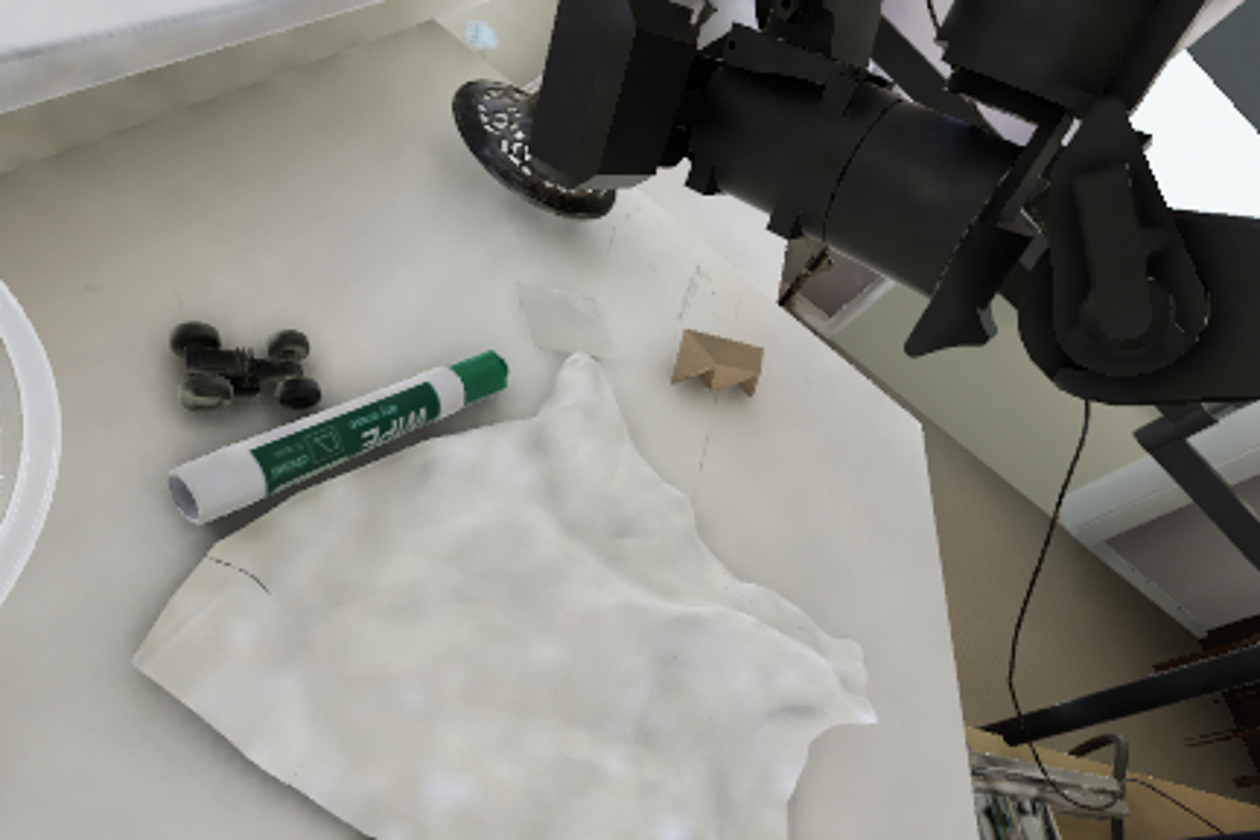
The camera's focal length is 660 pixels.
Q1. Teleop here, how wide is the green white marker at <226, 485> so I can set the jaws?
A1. 17 mm

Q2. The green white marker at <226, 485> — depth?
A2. 174 mm

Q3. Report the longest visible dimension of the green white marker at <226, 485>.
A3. 91 mm

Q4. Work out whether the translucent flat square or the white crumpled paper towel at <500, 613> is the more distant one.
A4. the translucent flat square

